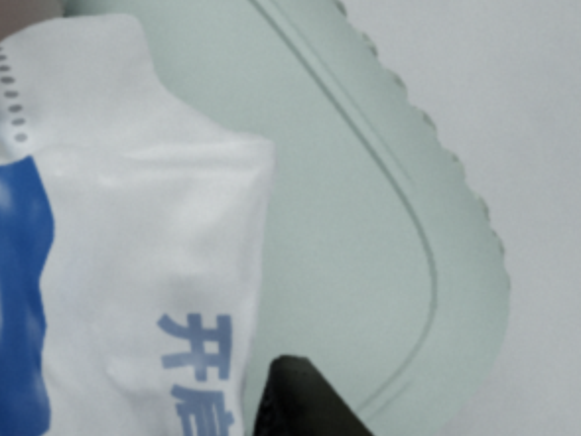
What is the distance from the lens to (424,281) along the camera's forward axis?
0.715 ft

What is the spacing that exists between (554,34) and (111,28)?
10.43 inches

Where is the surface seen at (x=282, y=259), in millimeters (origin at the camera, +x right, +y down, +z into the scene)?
(-2, 9, 213)

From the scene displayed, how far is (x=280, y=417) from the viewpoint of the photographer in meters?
0.10

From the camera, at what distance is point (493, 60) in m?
0.33

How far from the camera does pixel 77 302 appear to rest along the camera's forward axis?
0.08m

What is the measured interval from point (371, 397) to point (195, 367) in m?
0.14

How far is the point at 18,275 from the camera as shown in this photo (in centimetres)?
8.0

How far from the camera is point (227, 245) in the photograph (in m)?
0.08

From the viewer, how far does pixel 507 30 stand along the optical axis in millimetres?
333

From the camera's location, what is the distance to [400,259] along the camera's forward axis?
21.7cm

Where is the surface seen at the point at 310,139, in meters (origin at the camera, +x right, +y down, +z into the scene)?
(0.004, -0.016, 0.215)

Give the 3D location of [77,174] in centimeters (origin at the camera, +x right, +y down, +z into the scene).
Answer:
(-1.7, -0.4, 7.9)

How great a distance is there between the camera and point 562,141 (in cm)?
33.4
